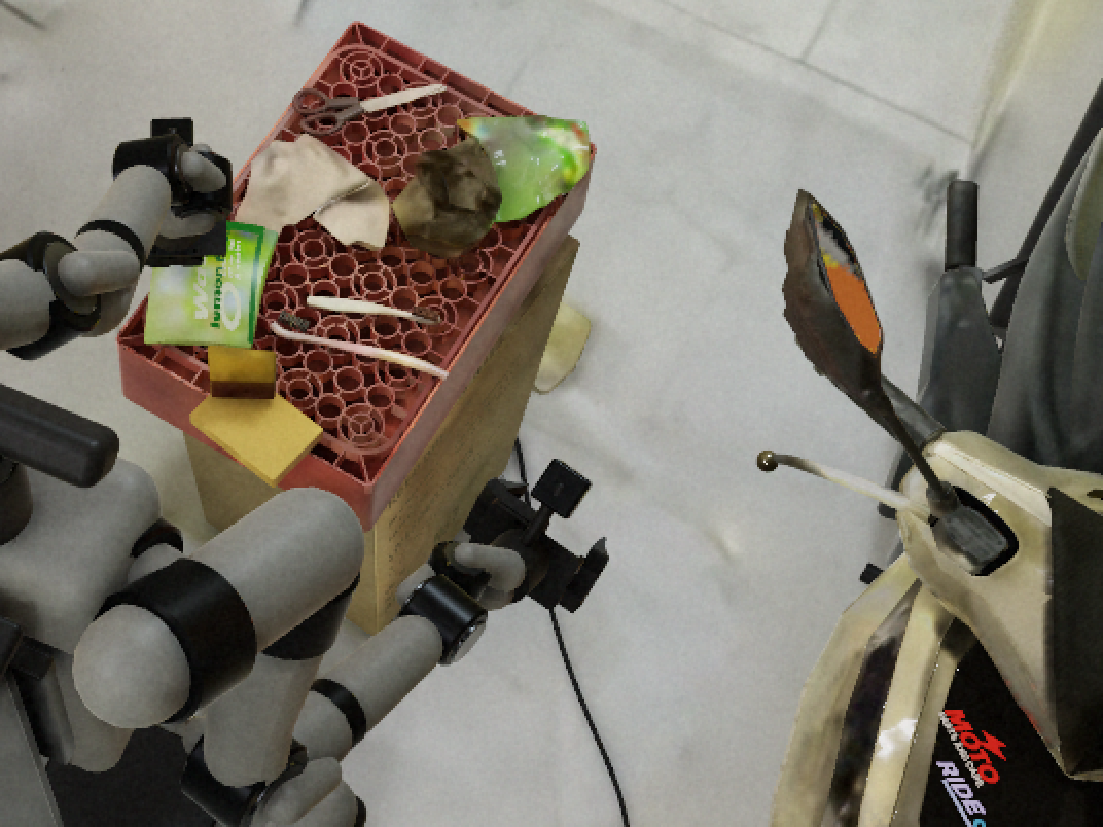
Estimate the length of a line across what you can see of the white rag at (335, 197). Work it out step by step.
Real span ~ 14.9 cm
Endpoints: (251, 172), (388, 213)
Span in pixels = sqrt((388 - 251)**2 + (213 - 172)**2) = 143 px
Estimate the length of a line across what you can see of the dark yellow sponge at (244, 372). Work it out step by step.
Real span ~ 6.6 cm
Endpoints: (209, 372), (277, 372)
Span in pixels = 277 - 209 = 68 px
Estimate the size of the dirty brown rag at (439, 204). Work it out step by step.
Real span ~ 11.4 cm
Endpoints: (401, 224), (496, 176)
Span in pixels = sqrt((496 - 401)**2 + (224 - 176)**2) = 106 px
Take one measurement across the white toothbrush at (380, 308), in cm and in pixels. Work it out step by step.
Real span ~ 13.5 cm
Endpoints: (308, 298), (440, 317)
Span in pixels = sqrt((440 - 308)**2 + (317 - 298)**2) = 133 px
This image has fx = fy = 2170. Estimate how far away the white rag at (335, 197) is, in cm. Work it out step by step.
Depth = focal length * real span / span in pixels = 2170 * 14.9 / 143 = 226.1 cm
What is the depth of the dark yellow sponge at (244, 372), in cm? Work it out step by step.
Depth = focal length * real span / span in pixels = 2170 * 6.6 / 68 = 210.6 cm
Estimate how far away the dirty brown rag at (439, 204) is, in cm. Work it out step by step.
Depth = focal length * real span / span in pixels = 2170 * 11.4 / 106 = 233.4 cm
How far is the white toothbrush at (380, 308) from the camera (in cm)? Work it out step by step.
Depth = focal length * real span / span in pixels = 2170 * 13.5 / 133 = 220.3 cm
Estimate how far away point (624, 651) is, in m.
2.709
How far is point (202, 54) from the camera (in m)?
3.077
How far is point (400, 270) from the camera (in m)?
2.229
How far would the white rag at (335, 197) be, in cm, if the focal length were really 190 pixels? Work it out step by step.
Depth = focal length * real span / span in pixels = 190 * 14.9 / 143 = 19.8 cm
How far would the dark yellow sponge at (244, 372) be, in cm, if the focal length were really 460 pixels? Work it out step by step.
Depth = focal length * real span / span in pixels = 460 * 6.6 / 68 = 44.6 cm
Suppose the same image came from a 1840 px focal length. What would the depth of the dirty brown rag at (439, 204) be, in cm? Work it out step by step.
Depth = focal length * real span / span in pixels = 1840 * 11.4 / 106 = 197.9 cm
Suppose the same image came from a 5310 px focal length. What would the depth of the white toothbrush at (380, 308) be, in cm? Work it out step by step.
Depth = focal length * real span / span in pixels = 5310 * 13.5 / 133 = 539.0 cm
